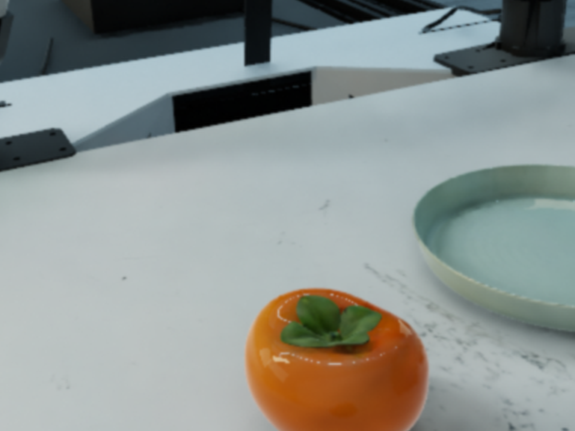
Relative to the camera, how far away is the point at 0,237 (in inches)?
23.56

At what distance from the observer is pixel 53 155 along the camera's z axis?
718 millimetres

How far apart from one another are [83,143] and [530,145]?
1.256ft

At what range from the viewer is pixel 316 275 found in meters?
0.549

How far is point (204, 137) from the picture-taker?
751 millimetres

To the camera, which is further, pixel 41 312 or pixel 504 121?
pixel 504 121

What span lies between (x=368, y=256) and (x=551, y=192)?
0.152 metres

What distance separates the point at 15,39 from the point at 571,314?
0.928 meters

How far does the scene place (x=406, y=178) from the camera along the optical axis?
0.669 metres

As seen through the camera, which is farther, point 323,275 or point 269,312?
point 323,275

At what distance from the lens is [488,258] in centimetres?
55.5

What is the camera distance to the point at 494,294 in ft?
1.614

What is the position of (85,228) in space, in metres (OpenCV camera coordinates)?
(-0.144, 0.009, 0.608)

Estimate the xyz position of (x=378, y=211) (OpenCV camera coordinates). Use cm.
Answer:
(6.3, -0.3, 62.3)

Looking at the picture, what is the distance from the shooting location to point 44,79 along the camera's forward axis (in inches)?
36.45

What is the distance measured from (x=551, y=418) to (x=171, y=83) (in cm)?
57.6
